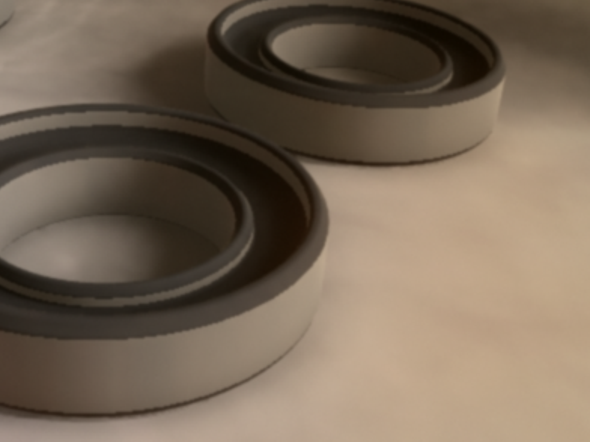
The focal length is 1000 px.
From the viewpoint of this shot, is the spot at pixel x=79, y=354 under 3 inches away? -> no
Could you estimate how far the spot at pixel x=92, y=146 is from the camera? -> 7.5 inches
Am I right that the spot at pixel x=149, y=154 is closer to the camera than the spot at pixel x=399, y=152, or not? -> yes
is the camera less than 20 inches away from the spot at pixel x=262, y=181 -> yes
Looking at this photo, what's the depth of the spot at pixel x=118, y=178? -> 7.6 inches
